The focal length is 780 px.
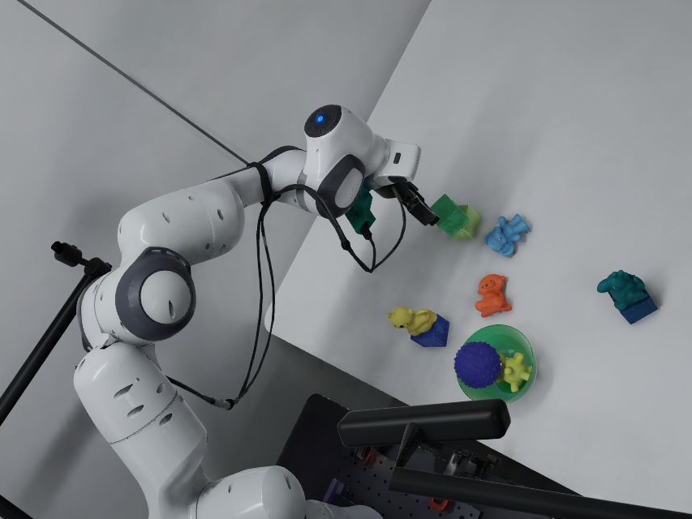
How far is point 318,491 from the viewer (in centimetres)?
147.8

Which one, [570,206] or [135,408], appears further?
[570,206]

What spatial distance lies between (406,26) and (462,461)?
115.9 centimetres

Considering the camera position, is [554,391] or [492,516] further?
[554,391]

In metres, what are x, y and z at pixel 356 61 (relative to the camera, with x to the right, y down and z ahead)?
(0.026, -0.483, 1.898)

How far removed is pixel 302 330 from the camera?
5.964ft

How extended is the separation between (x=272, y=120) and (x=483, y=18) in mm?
577

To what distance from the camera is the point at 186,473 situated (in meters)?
1.030

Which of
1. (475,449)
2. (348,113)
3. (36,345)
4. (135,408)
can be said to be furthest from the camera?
(475,449)

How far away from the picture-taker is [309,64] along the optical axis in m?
1.799

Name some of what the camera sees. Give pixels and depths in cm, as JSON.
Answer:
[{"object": "dark blue block", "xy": [642, 310], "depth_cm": 134.4}, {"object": "yellow toy", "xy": [412, 322], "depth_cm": 152.6}, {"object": "light blue doll", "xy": [504, 244], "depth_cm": 156.7}, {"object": "purple ball", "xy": [483, 367], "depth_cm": 137.7}, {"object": "green cube", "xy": [449, 223], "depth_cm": 157.4}, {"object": "blue cube", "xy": [442, 328], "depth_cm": 156.8}]

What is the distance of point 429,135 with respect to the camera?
6.001ft

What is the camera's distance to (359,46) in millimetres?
1892

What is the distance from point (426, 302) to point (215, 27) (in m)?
0.718

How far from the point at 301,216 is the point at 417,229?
0.321 metres

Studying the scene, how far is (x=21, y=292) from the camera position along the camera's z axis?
4.819 feet

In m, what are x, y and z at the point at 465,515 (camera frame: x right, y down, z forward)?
(0.196, 0.420, 1.279)

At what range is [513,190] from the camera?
1.629m
